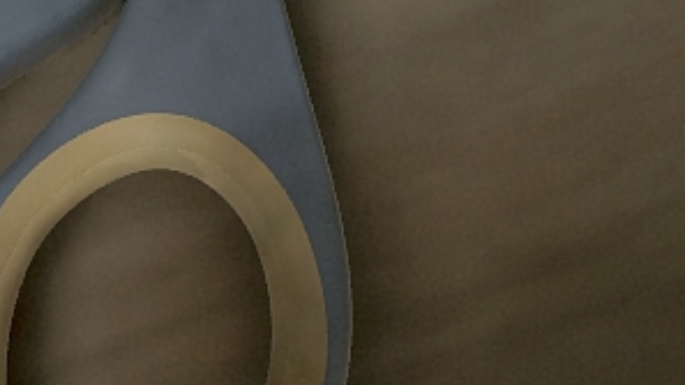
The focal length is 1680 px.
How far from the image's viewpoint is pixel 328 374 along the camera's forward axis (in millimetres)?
160

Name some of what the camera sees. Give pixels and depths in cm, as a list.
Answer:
- grey scissors [146,91]: 16.0 cm

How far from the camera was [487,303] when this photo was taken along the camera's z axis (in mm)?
172

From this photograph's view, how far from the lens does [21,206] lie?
15.9 centimetres

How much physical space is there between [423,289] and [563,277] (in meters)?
0.01

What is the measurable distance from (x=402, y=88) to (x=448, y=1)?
0.01 m

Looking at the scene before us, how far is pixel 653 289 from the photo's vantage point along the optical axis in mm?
174

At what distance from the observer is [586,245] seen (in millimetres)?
174

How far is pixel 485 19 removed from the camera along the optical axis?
0.18 m

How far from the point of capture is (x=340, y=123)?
0.17 meters

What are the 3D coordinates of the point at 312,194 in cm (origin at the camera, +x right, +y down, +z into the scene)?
(-0.3, 0.0, 16.1)

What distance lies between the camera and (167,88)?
161 millimetres

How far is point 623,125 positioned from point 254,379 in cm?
4.6

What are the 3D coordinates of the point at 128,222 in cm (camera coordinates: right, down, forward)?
(-2.2, 0.3, 17.1)
